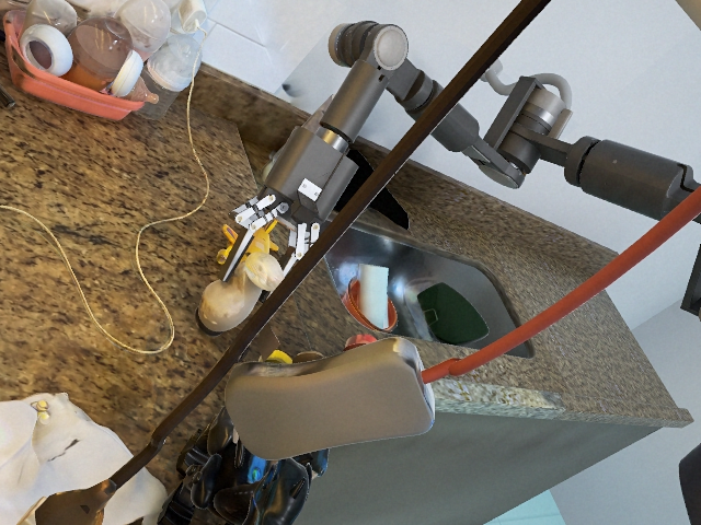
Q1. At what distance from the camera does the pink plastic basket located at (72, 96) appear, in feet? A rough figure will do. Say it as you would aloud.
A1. Three feet

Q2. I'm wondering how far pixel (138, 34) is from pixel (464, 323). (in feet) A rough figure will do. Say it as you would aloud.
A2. Three feet

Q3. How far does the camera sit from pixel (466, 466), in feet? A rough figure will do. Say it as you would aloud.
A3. Six feet

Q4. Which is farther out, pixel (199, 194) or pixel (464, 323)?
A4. Pixel (464, 323)

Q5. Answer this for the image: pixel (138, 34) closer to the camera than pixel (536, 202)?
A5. Yes

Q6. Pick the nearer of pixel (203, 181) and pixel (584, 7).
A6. Pixel (203, 181)

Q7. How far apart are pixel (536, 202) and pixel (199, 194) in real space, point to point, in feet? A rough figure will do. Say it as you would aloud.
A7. Three feet

